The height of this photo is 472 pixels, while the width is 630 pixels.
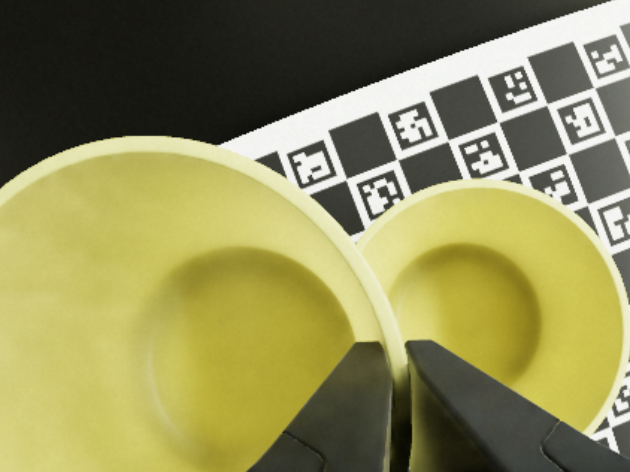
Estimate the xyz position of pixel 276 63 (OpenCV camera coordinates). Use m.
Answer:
(-0.015, -0.067, 0.288)

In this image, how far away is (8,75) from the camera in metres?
0.303

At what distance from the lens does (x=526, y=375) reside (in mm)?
250

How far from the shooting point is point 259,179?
10.3cm

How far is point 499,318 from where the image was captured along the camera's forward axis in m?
0.262

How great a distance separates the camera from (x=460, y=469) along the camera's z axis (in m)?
0.076

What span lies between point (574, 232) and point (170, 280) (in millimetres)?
104

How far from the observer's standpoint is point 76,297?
0.146 metres

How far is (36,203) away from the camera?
0.371 feet

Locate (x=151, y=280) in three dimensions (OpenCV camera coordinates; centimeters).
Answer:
(-3.8, 1.0, 17.3)

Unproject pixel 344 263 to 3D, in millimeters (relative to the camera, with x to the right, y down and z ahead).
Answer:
(4, 4, 104)

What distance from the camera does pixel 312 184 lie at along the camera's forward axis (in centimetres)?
27.7

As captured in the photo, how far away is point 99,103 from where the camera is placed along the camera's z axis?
296 millimetres
